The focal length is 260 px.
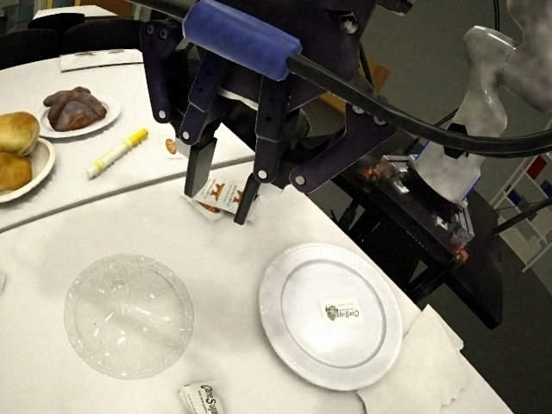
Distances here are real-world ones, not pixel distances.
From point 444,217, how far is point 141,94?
0.76 meters

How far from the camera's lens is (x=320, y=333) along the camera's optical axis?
0.823 feet

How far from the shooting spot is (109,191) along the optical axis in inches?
11.31

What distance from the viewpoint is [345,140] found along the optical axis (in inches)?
4.10

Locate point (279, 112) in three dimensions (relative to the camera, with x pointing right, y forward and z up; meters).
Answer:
(0.002, 0.103, 0.039)

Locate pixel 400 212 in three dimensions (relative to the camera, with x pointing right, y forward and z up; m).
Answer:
(0.251, 0.482, -0.011)

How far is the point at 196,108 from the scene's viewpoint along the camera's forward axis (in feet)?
0.39

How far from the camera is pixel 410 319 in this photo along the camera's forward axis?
30.2 centimetres

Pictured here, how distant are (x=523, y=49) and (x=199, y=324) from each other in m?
0.66

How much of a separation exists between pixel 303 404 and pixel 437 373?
0.641 ft

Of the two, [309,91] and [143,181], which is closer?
[309,91]

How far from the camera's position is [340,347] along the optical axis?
245 millimetres

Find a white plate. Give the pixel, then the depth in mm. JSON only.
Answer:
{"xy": [326, 356], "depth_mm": 232}

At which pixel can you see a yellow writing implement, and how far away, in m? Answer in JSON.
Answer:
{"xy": [89, 172], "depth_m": 0.280}

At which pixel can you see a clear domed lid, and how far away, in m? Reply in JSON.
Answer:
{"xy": [151, 319], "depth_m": 0.182}

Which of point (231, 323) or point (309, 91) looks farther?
point (231, 323)

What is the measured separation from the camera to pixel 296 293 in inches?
10.97

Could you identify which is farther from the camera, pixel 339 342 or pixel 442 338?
pixel 442 338

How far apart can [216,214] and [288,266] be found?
4.39 inches

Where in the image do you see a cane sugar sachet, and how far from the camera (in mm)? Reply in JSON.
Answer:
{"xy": [191, 393], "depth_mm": 163}

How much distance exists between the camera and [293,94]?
0.337ft
